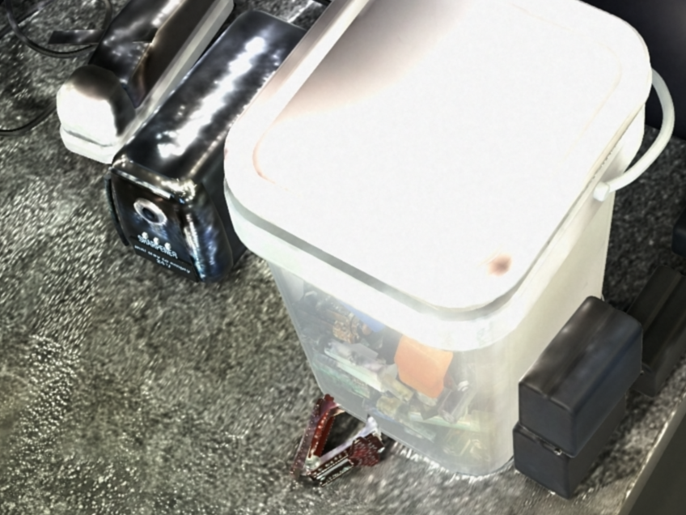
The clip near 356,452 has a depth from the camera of 1146 mm.
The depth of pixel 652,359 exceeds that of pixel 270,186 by 160 mm.
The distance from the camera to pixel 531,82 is 1013 mm.
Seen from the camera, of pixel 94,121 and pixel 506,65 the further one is pixel 94,121.
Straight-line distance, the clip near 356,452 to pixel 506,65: 270 mm.
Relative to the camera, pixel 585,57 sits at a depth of 1018 mm.
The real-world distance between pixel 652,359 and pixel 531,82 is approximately 221 mm.
